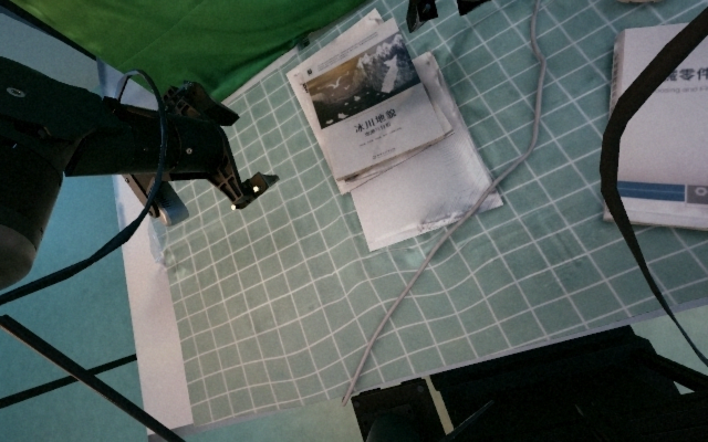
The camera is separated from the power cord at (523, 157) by 35.8 centimeters.
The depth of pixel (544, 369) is 72.1 centimeters.
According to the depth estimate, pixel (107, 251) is 14.0 centimeters from the camera.
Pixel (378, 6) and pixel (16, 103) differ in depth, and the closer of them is pixel (16, 103).
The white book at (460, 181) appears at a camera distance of 38.1 centimeters.
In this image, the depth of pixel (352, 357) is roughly 39.5 centimeters.
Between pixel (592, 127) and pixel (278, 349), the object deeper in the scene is pixel (278, 349).
